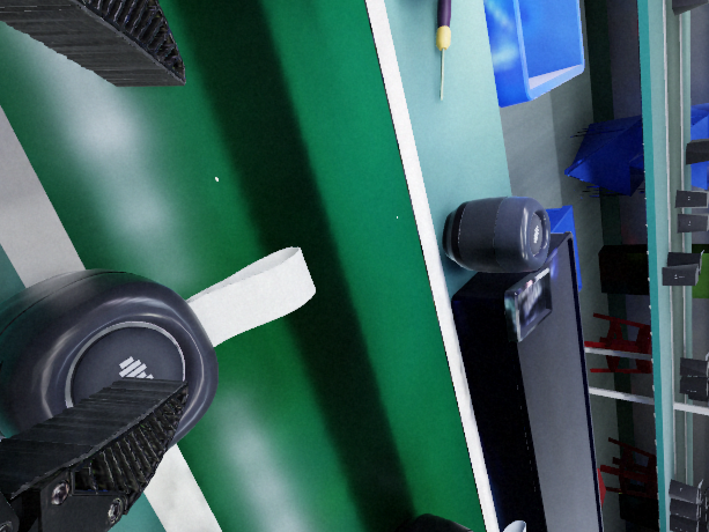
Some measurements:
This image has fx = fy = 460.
The screwdriver at pixel (443,36) appears at a camera distance of 708mm.
Pixel (118,303) appears at a camera distance of 245mm.
Pixel (553,52) appears at a camera distance of 1186mm.
